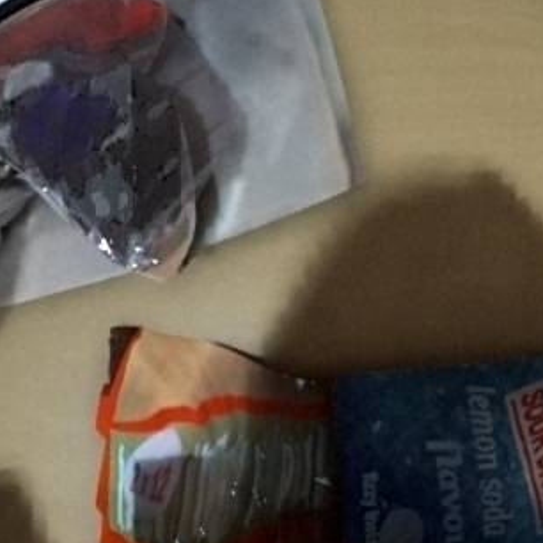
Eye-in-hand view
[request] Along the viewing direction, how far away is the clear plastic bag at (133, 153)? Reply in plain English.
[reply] Roughly 126 mm.
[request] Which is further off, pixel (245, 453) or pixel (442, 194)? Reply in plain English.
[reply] Pixel (442, 194) is the farther one.
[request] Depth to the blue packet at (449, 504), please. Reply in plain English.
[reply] Around 140 mm.
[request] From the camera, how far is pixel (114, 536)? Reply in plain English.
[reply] About 139 mm.
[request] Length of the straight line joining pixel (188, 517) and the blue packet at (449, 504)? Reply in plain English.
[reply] Looks like 90 mm.
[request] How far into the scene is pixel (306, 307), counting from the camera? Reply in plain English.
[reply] Close to 172 mm.
